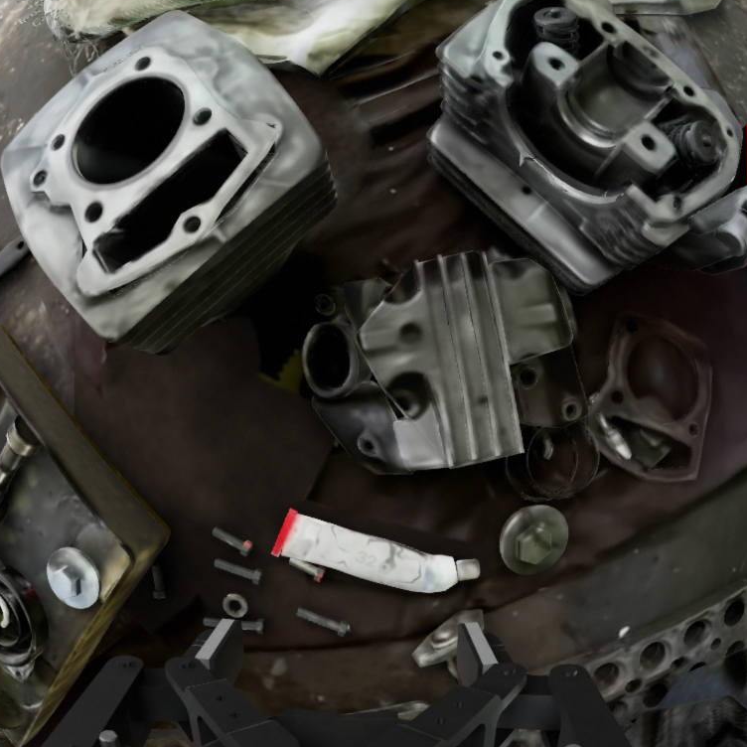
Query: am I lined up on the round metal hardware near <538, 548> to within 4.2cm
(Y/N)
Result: N
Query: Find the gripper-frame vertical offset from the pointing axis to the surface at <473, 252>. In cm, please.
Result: 16.8cm up
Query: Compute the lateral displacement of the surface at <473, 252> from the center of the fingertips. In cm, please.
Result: 5.8cm right
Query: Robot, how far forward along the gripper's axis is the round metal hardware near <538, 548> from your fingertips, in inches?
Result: 2.2in
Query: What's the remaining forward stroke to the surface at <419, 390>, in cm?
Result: 3.5cm
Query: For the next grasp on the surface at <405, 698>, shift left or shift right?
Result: right
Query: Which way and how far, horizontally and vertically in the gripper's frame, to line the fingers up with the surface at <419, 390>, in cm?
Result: 3.0cm right, 10.2cm up
